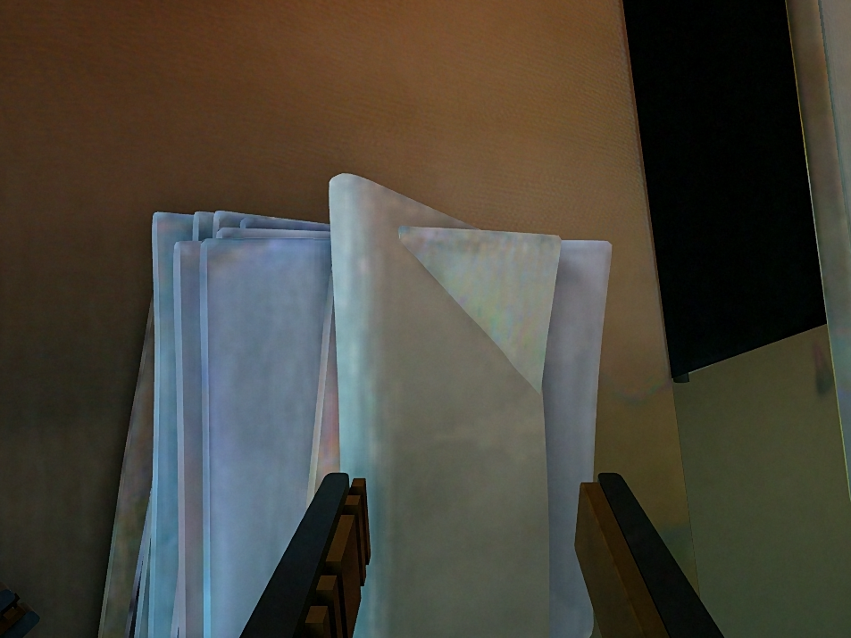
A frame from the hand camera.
move needed by the fingertips to reach the spot at x=118, y=548, gripper frame left: 5.0 in, down: 3.0 in, forward: 2.6 in
In the gripper's frame, where vertically is the spot at x=564, y=258 compared with the gripper's line of pointing? up: 1.0 in
Which way, and how far, should the hand shift sideways to be centered on the spot at x=564, y=258? right: 1.4 in
Which way is the spot at x=99, y=90 from the gripper, left or right? left
Determine if the end effector, advanced 9 in along its pointing direction, would still be short of the spot at x=564, y=258. (Y/N) N
